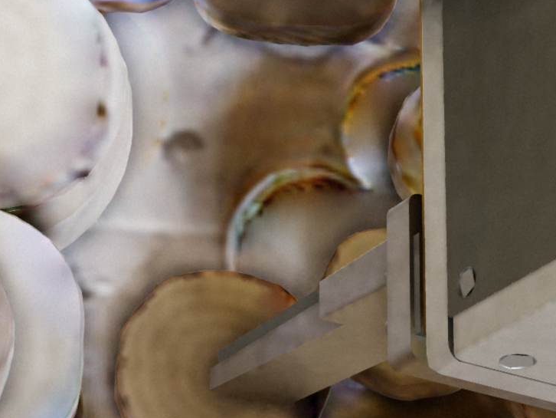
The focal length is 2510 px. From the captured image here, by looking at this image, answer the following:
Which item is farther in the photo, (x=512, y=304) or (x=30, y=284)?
(x=30, y=284)

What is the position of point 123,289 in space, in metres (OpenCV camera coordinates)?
(-0.029, 0.015, 0.472)

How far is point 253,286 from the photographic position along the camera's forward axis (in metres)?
0.47

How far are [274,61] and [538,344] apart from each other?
0.16m

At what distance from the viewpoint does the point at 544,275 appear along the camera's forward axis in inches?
13.26

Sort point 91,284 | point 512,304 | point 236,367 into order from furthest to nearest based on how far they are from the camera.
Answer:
point 91,284, point 236,367, point 512,304

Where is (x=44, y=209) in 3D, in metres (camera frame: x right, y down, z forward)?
(-0.043, 0.000, 0.461)

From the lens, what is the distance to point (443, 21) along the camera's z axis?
37.5 centimetres

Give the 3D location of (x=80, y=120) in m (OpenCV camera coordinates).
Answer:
(-0.037, -0.016, 0.468)

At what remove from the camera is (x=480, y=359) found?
0.35 metres

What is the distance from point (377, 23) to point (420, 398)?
7.5 centimetres

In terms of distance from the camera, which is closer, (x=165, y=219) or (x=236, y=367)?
(x=236, y=367)

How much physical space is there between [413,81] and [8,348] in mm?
109

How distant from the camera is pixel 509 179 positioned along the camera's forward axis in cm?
35.0

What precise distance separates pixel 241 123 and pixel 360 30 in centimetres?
2.9

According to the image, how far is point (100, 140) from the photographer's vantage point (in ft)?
1.53

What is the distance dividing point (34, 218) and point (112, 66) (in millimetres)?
34

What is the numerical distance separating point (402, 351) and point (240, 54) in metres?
0.14

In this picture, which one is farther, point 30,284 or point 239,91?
point 239,91

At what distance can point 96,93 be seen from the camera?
0.47 m

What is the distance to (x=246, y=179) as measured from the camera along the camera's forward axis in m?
0.48

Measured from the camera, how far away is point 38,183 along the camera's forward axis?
0.46m

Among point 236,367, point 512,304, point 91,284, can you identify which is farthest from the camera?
point 91,284
